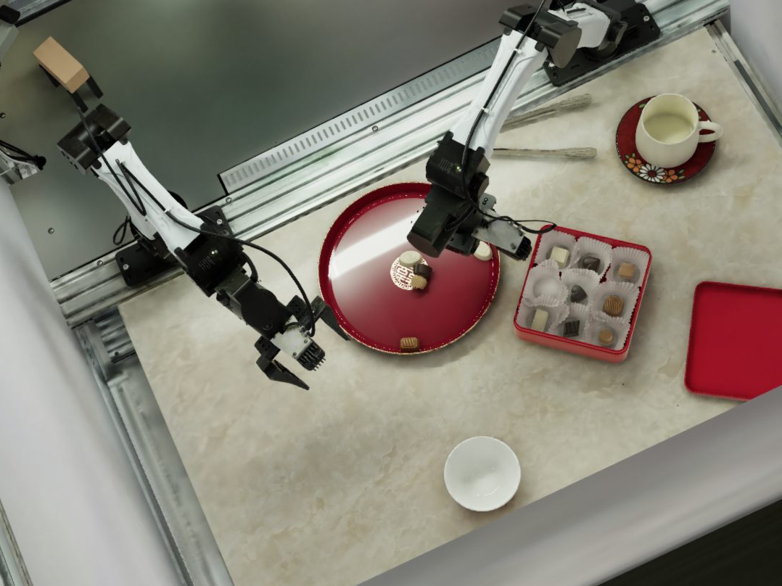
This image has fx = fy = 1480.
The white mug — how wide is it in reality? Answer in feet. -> about 0.4 ft
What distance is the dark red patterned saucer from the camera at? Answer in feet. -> about 8.1 ft
